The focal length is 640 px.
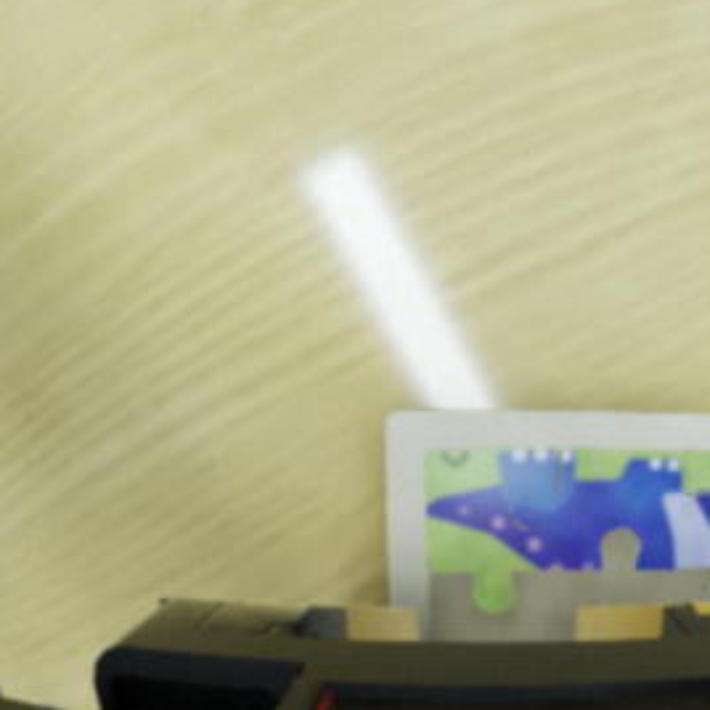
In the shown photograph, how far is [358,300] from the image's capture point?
0.146 meters

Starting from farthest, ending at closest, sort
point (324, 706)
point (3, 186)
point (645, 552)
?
1. point (3, 186)
2. point (645, 552)
3. point (324, 706)

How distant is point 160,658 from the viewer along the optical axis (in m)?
0.052

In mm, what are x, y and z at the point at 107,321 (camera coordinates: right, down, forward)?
(-65, -10, 159)

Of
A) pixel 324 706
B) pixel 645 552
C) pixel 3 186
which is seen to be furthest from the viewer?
pixel 3 186

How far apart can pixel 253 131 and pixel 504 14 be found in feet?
0.221

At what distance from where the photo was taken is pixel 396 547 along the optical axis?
0.138 metres

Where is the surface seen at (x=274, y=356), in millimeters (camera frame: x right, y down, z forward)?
(-19, 0, 150)

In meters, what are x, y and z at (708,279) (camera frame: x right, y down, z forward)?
(0.080, -0.020, 0.131)

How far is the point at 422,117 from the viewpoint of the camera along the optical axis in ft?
0.476

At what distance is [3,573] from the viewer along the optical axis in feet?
0.544

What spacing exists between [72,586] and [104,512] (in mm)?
26

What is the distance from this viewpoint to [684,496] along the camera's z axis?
0.126 metres

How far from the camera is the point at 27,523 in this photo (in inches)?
6.45

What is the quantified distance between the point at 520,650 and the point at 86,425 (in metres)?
0.140

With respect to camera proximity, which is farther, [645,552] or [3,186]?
[3,186]

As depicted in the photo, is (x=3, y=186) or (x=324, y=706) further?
(x=3, y=186)

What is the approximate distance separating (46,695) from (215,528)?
8.7cm

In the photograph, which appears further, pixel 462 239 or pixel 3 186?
pixel 3 186

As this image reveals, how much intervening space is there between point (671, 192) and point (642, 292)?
0.026 metres

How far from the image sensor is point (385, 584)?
0.470ft

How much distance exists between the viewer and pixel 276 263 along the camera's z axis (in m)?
0.151

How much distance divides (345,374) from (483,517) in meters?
0.045
